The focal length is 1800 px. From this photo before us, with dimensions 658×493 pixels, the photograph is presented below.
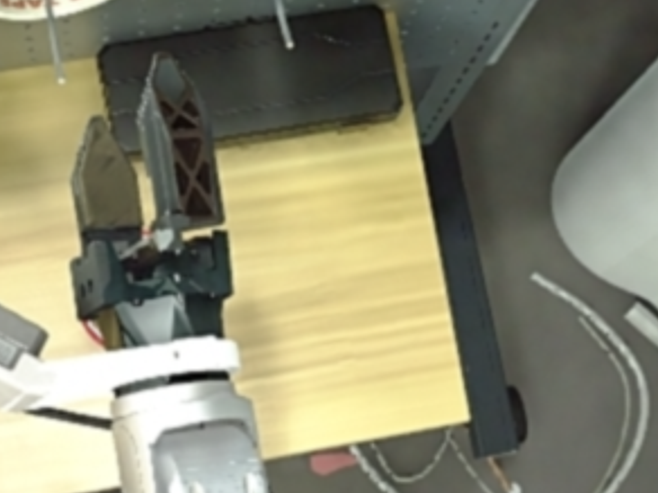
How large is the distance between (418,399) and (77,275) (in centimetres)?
49.4

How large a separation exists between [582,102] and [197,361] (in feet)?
4.074

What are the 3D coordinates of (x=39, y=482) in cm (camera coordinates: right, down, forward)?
(-19.0, 15.5, 118.8)

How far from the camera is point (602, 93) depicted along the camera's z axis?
1.922 meters

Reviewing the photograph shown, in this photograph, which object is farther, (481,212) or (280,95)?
(481,212)

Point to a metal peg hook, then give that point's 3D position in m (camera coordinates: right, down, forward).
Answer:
[278,1], at (-0.028, -0.135, 0.988)

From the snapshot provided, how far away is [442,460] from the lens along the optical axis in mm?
1825

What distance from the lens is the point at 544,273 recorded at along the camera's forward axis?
1.876 m

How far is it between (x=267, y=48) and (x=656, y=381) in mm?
795

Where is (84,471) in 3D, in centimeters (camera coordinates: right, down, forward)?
(-16.1, 14.9, 119.3)

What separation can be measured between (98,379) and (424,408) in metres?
0.523

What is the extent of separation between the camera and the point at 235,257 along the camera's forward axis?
1.232m

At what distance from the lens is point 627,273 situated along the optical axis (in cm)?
181.6

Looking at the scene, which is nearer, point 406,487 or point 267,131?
point 267,131

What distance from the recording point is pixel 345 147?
4.122 feet

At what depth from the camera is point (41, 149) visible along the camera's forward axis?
1233 mm

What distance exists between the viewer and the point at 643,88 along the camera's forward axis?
155.8cm

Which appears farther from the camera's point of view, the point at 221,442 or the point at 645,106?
the point at 645,106
